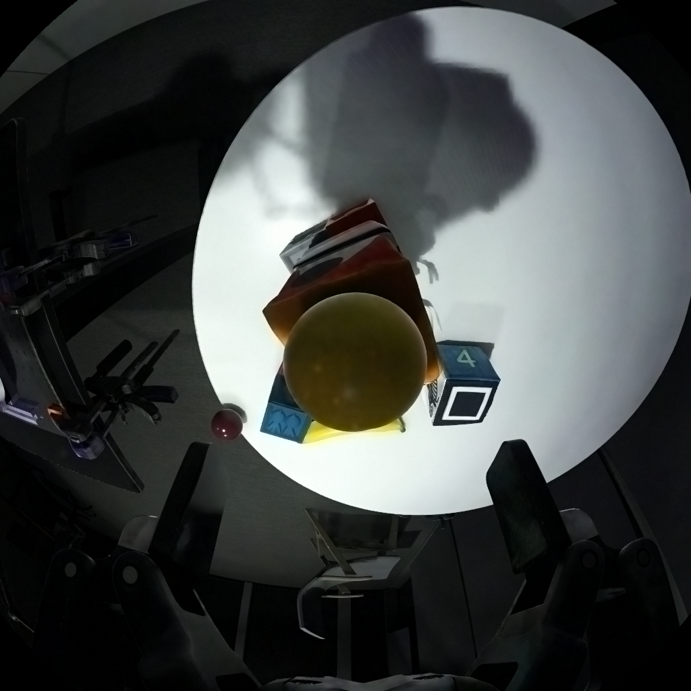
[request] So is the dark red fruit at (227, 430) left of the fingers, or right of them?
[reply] Left, that's it.
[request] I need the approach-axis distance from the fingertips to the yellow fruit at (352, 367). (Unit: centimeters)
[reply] 1.7 cm in the pointing direction.
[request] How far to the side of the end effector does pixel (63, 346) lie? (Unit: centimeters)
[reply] Roughly 35.4 cm left for pixel (63, 346).
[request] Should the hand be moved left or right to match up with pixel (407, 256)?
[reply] Going by the photo, right.
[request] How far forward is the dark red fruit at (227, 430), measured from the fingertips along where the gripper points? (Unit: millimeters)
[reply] Still 233 mm.
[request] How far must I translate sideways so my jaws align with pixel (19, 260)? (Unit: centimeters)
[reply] It comes to 37.9 cm left.
